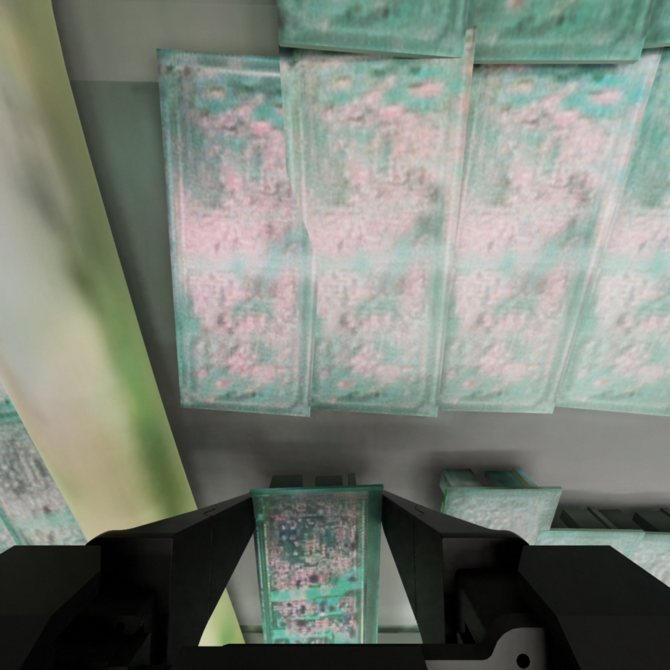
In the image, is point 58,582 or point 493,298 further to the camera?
point 493,298

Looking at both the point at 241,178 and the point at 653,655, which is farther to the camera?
the point at 241,178

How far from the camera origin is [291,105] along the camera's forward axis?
0.284ft

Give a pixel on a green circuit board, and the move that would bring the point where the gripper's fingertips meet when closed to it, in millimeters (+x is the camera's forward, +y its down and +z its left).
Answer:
[307, 550], offset (-10, 23, 9)

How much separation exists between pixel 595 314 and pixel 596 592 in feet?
0.354

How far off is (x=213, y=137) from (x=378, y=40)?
6.6 centimetres

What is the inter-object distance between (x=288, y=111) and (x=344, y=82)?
22 mm

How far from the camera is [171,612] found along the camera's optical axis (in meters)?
0.071

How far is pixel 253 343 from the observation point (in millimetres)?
110

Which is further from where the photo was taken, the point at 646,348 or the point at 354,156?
the point at 646,348

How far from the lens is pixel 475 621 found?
0.061 meters

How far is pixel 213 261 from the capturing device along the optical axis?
102mm

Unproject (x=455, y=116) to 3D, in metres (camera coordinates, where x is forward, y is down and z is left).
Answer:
(0.083, -0.078, -0.043)

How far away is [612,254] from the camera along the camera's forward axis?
0.336 feet

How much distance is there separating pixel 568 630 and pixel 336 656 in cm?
4.9

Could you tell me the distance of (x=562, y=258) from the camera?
0.099 m

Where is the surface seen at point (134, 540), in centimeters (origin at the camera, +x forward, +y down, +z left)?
(7.2, 6.4, 6.3)

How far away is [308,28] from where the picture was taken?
75 mm
